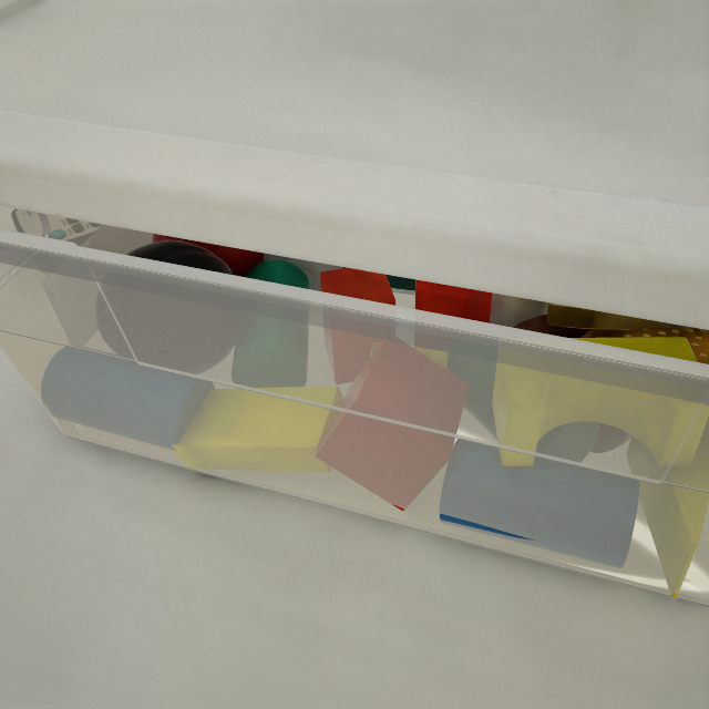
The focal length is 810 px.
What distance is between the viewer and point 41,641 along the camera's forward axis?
0.849 feet

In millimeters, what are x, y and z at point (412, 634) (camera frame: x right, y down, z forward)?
(18, 89, 256)

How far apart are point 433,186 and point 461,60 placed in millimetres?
79

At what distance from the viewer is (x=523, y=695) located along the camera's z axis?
0.788ft

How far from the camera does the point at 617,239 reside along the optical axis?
14.7 cm

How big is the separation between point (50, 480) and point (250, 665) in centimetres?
11.4

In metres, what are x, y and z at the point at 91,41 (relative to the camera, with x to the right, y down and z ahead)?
(-0.079, -0.094, 0.243)

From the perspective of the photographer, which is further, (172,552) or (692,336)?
(692,336)

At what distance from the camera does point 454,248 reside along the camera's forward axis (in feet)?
0.507

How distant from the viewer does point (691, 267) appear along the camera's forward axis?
142 millimetres

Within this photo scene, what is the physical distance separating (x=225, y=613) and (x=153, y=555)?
3.6 cm

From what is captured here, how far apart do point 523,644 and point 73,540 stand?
0.521 feet

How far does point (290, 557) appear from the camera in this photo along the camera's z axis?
27.9cm

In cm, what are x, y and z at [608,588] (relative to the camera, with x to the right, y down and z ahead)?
(8.4, 7.7, 26.6)

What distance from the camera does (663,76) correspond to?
21.2cm

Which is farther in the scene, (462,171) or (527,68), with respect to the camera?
(527,68)

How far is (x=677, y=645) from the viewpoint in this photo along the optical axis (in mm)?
250

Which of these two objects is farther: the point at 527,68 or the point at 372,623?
the point at 372,623

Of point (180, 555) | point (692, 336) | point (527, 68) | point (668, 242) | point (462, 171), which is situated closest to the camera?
point (668, 242)

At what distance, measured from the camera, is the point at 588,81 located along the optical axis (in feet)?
0.694

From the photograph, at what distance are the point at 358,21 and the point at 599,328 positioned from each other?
0.477 feet

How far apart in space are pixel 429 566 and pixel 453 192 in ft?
0.503

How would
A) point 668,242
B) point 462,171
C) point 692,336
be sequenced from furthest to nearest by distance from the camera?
point 692,336
point 462,171
point 668,242
